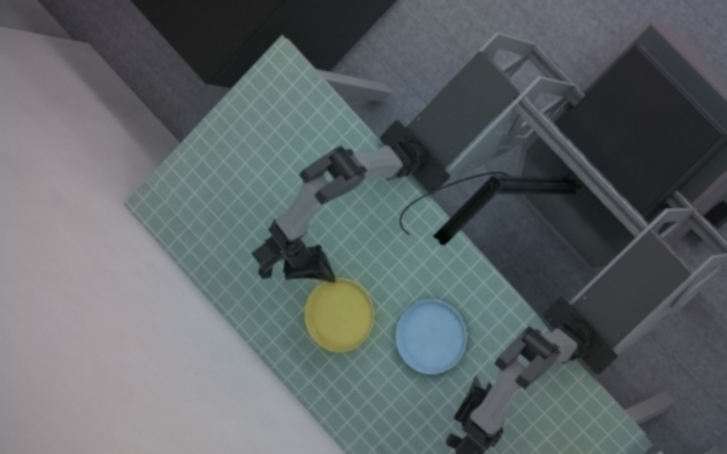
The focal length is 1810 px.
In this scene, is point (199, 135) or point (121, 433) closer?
point (121, 433)

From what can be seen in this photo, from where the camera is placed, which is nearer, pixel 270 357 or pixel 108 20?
pixel 270 357

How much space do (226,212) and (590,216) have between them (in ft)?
3.106

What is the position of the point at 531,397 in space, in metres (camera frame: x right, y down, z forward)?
(0.407, 0.414, 4.398)

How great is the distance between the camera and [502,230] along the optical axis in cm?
518.5

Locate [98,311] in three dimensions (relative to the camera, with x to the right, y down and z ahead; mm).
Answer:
(-605, 192, 4142)

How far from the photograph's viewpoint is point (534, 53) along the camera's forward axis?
475.3cm

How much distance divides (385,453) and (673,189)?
38.60 inches

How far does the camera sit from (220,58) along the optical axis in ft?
15.583

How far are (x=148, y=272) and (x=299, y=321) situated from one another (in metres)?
0.401

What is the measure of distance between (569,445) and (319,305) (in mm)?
705

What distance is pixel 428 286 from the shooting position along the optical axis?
448.9cm

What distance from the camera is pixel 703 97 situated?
4.628m

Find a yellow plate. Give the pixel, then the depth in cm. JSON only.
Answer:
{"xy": [337, 324], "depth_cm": 449.1}

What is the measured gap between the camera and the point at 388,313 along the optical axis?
452.5 cm

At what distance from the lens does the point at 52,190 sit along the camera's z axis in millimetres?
4500

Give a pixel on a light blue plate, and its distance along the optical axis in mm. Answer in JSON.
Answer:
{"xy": [419, 345], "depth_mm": 4480}

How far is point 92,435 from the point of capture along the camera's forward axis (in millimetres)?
3652

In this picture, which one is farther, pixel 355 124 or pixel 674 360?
pixel 674 360
